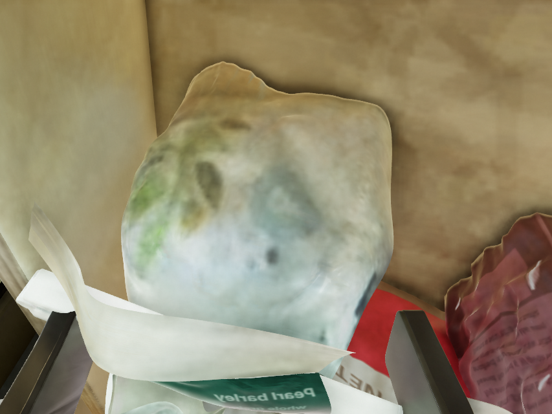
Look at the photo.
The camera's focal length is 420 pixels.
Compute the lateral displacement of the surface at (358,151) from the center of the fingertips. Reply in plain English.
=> To line the gripper up with the surface at (358,151), it needs to move 3.7 centimeters right.
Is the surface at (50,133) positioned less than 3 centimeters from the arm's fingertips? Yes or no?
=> no
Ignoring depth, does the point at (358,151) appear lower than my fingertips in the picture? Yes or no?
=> No.
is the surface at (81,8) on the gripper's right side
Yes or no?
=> no
